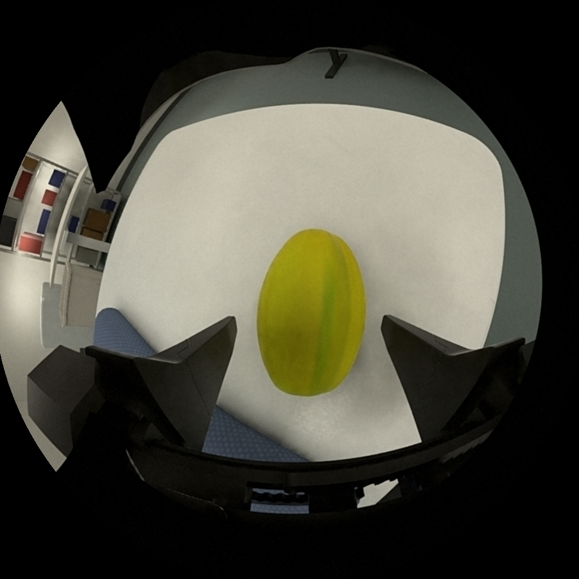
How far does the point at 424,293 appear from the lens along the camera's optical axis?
129 millimetres

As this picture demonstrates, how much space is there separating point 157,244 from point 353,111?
0.996ft

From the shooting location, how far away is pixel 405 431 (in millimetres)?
118

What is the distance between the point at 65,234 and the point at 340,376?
1.540 meters

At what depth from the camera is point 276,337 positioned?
0.304 feet

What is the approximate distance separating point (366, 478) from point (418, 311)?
5.24 inches

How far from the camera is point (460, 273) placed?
0.391ft

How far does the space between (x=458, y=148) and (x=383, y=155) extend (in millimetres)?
89

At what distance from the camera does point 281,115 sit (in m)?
0.196

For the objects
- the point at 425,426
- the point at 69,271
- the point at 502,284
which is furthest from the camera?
the point at 69,271

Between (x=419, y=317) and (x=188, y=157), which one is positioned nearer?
(x=419, y=317)

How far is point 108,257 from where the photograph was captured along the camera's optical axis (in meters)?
0.314

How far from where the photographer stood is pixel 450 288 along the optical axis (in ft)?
0.399

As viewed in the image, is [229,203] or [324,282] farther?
[229,203]

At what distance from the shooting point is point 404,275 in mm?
136

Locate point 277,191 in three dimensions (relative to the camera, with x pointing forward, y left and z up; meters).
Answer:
(0.181, 0.011, 0.094)

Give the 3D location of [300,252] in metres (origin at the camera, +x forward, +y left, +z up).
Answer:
(0.100, -0.005, 0.018)
